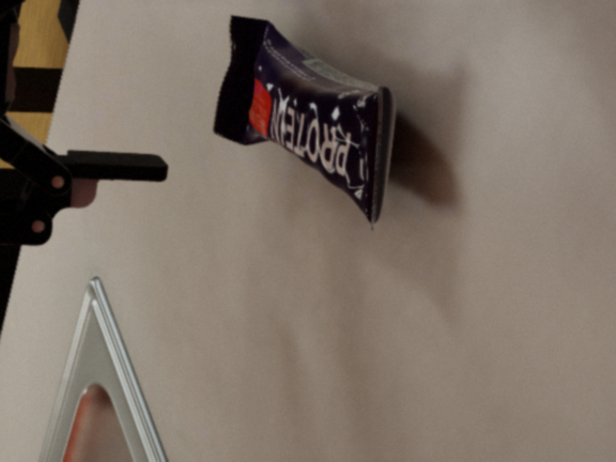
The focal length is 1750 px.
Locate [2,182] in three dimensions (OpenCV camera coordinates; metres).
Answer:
(-0.213, -0.034, 1.218)

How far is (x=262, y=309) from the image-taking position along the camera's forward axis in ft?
2.353

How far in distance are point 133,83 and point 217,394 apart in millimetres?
179

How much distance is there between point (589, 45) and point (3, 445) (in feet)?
2.122

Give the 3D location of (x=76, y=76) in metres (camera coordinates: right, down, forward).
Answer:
(-0.124, -0.083, 0.938)

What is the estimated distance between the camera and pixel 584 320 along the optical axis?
51.0cm

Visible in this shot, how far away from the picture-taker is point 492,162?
21.88 inches

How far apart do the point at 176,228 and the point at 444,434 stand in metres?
0.255

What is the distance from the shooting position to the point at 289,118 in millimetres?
628

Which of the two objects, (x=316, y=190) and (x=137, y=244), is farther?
(x=137, y=244)

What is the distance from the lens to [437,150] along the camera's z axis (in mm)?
587

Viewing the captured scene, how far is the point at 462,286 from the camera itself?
0.573 meters

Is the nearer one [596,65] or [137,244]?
[596,65]

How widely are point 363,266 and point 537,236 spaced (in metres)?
0.116

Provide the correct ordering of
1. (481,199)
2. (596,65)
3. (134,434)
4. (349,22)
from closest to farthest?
(596,65)
(481,199)
(349,22)
(134,434)

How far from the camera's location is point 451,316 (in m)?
0.579

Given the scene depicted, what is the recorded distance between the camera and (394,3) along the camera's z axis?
2.018ft

